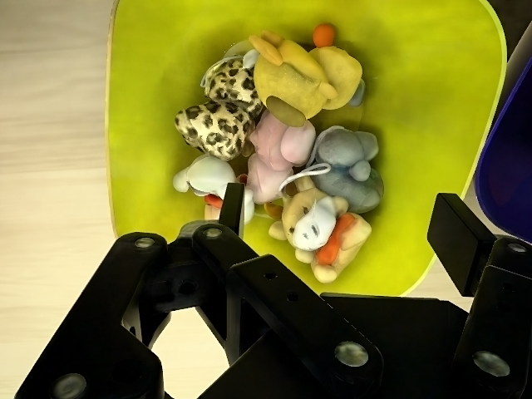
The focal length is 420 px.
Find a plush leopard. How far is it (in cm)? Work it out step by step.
Location: (233, 120)
Opposite edges: (209, 155), (232, 55)
Span in the image = √((232 - 209)² + (155 - 55)²) = 103 px
Physical span ≈ 6.3 cm
Distance = focal length × physical span / span in the image = 420 × 6.3 / 103 = 25.7 cm
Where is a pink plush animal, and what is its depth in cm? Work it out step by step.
Location: (274, 154)
Opposite edges: (248, 167), (314, 130)
Span in the image = √((314 - 248)² + (167 - 130)²) = 76 px
Physical span ≈ 5.1 cm
Distance = focal length × physical span / span in the image = 420 × 5.1 / 76 = 28.2 cm
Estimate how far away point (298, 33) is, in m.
0.265
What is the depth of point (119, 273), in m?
0.101
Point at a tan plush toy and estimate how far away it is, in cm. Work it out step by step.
Location: (330, 224)
Opposite edges: (284, 195), (353, 259)
Span in the image = √((353 - 284)² + (259 - 195)²) = 94 px
Physical span ≈ 6.2 cm
Distance = focal length × physical span / span in the image = 420 × 6.2 / 94 = 27.7 cm
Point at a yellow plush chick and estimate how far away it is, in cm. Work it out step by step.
Location: (332, 75)
Opposite edges: (254, 81), (361, 68)
Span in the image = √((361 - 254)² + (81 - 68)²) = 108 px
Physical span ≈ 6.4 cm
Distance = focal length × physical span / span in the image = 420 × 6.4 / 108 = 24.9 cm
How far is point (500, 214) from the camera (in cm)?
25.2
